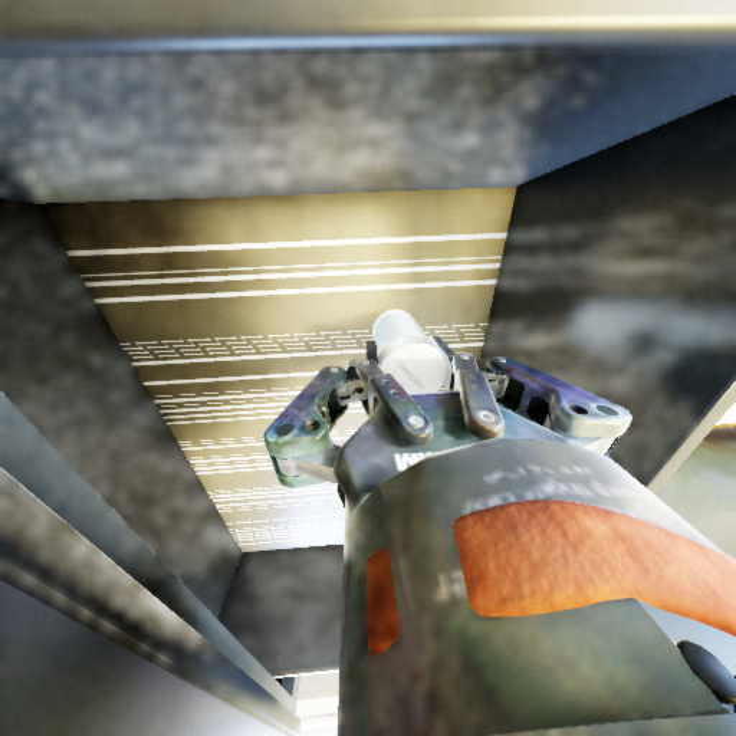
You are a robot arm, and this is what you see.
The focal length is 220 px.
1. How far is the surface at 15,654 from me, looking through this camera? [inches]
2.4
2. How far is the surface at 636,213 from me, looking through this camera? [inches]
4.2
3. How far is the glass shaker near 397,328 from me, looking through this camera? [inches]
6.2
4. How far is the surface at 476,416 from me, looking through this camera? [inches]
3.1
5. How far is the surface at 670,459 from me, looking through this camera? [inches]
3.9
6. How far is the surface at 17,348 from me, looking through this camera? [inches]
6.1
